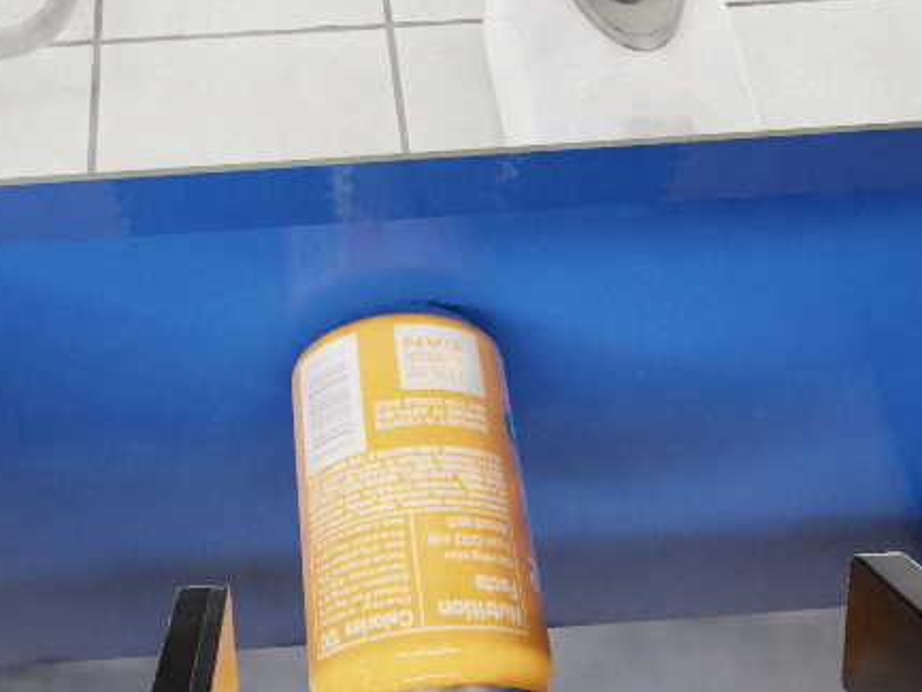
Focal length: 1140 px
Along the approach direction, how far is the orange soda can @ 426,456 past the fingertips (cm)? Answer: Roughly 10.0 cm
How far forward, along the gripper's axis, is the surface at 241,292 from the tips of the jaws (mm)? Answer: Roughly 129 mm
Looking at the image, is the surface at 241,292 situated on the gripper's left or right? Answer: Left
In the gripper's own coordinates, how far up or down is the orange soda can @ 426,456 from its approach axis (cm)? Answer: Down 1.2 cm
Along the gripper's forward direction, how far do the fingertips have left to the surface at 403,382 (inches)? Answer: Roughly 4.5 in
